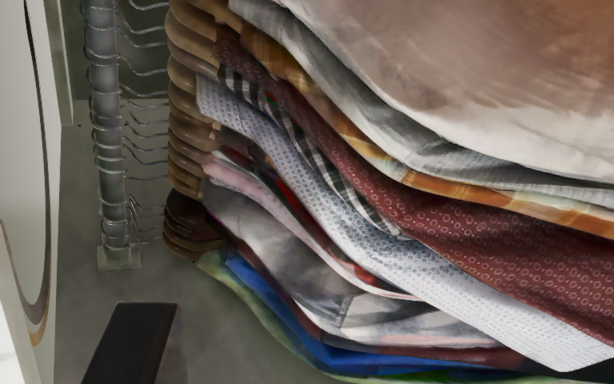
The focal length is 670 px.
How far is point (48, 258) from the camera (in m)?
0.700
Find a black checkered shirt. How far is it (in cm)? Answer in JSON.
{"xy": [330, 174], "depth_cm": 52.9}
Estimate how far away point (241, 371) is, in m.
0.733
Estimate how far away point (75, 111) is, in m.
0.975
